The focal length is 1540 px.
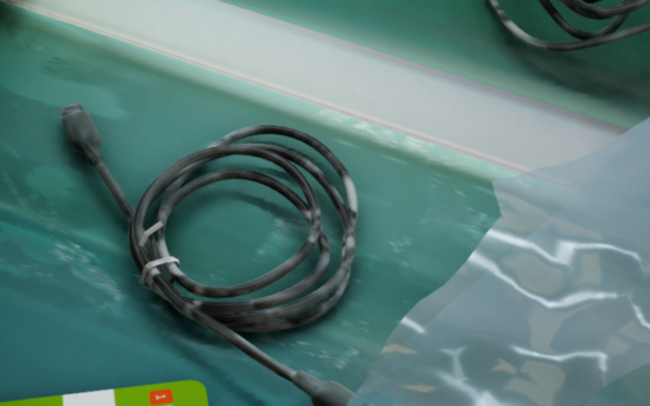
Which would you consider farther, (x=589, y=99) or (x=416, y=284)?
(x=589, y=99)

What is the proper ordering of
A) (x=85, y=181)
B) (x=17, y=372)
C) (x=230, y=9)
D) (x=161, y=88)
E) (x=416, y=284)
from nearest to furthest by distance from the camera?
(x=17, y=372) < (x=416, y=284) < (x=85, y=181) < (x=161, y=88) < (x=230, y=9)

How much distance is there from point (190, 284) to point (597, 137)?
0.180 meters

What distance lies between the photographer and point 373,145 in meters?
0.584

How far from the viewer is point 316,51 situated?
2.062ft

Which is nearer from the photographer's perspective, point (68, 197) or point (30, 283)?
point (30, 283)

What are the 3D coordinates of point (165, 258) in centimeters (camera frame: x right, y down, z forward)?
(-5.3, 1.9, 51.3)

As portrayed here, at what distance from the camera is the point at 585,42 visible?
0.610 meters

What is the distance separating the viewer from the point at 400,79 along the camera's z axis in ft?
2.017

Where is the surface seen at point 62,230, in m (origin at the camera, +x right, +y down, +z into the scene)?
(-0.093, 0.010, 0.544)

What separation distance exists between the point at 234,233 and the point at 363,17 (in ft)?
0.511

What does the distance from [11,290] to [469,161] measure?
0.580 ft

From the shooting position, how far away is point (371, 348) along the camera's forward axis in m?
0.504

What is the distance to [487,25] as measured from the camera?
659 millimetres

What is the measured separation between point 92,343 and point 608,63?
0.852 feet

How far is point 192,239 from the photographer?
1.779 ft

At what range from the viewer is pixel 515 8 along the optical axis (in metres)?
0.670
